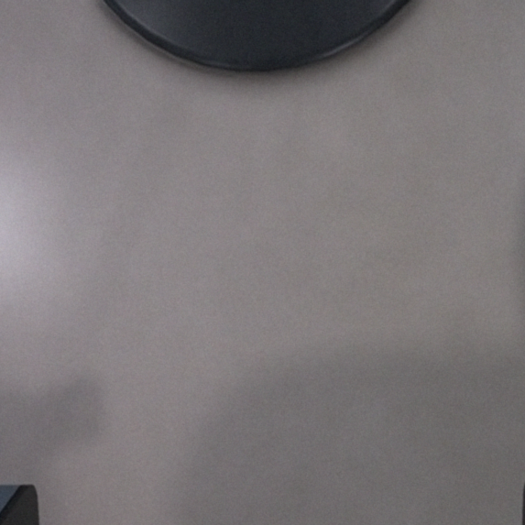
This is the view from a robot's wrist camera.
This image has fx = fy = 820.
What is the forward (approach-axis) distance from the jaw tips to pixel (355, 202)? Use a full sentence.
=> Measured along the approach axis, the fingertips are short of pixel (355, 202) by 336 mm.
Estimate how far pixel (355, 202) sits to the left or right of the gripper tips. Use a full sentence.
=> The horizontal offset in the image from the tool tip to pixel (355, 202) is 48 mm right.
What's the sideways correction so the jaws line up with pixel (356, 202)? Use a full sentence.
=> I need to move sideways to line up with pixel (356, 202), and the move is 49 mm right.
How much further along its pointing direction must the tool tip go to reach the level of pixel (38, 216)? Use a full sentence.
=> The along-axis distance from the fingertips to pixel (38, 216) works out to 351 mm.
